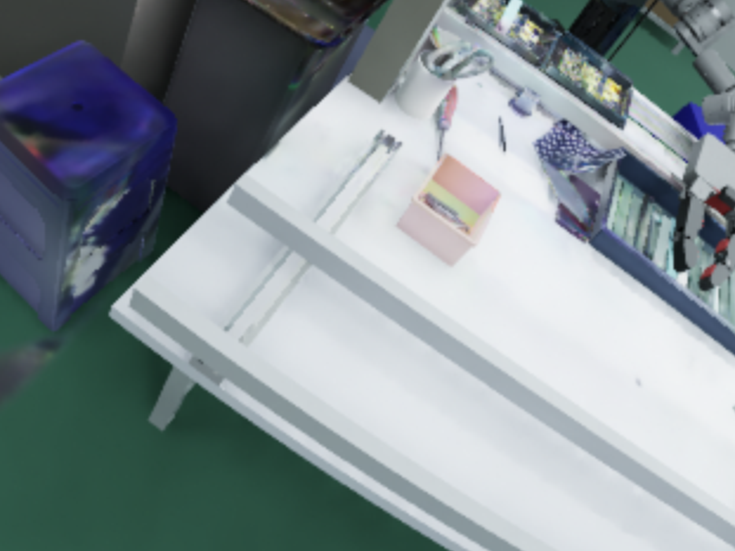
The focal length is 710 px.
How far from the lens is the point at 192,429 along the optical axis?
1.516 m

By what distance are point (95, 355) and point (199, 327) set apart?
34.91 inches

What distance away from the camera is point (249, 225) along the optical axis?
0.923 metres

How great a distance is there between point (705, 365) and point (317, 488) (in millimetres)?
872

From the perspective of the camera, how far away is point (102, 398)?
4.789ft

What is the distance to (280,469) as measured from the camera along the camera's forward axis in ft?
5.101

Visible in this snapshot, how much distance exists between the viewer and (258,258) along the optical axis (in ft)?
2.954

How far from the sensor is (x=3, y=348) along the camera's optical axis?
55.47 inches

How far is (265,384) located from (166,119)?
782 millimetres

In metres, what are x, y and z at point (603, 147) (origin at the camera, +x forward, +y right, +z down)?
(1.426, 0.501, -0.260)

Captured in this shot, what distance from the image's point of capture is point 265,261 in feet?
2.964

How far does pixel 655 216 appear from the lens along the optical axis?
134.3cm

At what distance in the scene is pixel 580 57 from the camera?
1444 millimetres

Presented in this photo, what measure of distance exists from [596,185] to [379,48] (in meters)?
0.521

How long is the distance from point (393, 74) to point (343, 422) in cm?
62.2

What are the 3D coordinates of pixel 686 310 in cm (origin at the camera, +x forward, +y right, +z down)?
(121.3, 58.2, 7.5)

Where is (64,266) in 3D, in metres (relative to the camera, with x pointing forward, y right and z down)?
(1.315, -0.595, -0.009)

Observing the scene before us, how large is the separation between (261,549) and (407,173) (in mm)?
862
